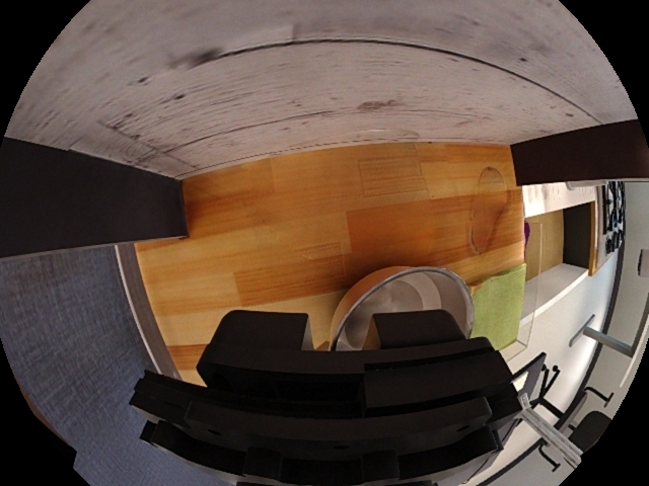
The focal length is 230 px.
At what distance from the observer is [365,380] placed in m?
0.033

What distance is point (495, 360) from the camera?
3.2 centimetres

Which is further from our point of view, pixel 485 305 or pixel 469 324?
pixel 485 305

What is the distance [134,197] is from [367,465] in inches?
5.56

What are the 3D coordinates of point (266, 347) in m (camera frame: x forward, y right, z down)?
(0.039, -0.011, 0.020)

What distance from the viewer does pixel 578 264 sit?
0.290 metres

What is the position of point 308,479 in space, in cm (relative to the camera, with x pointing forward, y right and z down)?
(2.6, -0.3, 4.2)

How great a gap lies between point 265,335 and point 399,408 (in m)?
0.028

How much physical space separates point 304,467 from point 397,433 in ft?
0.067

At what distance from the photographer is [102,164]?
67 mm

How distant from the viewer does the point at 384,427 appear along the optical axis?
2.4cm

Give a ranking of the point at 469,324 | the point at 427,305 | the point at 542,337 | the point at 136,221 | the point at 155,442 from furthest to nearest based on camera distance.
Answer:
1. the point at 542,337
2. the point at 427,305
3. the point at 469,324
4. the point at 136,221
5. the point at 155,442

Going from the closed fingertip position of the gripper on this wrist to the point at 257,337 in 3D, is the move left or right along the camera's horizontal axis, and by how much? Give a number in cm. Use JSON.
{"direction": "left", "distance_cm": 1.9}

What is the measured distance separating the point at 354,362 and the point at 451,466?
31mm

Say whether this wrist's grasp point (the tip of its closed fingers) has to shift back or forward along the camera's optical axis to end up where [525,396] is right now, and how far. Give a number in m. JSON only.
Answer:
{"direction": "forward", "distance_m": 0.108}

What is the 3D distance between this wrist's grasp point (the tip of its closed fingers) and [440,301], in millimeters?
102

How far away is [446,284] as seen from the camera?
0.159 m

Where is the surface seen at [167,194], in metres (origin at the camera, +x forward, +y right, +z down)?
(0.132, -0.107, -0.033)

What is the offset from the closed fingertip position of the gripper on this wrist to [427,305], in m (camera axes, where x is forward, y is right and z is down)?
(0.040, 0.087, -0.015)

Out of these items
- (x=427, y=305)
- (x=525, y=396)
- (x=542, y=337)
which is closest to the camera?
(x=427, y=305)

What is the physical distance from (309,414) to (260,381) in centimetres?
1.1

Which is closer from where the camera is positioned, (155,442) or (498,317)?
(155,442)

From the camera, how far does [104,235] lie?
6.9 centimetres

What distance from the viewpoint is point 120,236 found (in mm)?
80

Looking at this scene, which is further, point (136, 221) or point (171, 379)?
point (136, 221)

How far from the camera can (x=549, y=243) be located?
1.075ft

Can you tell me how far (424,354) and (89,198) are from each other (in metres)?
0.123
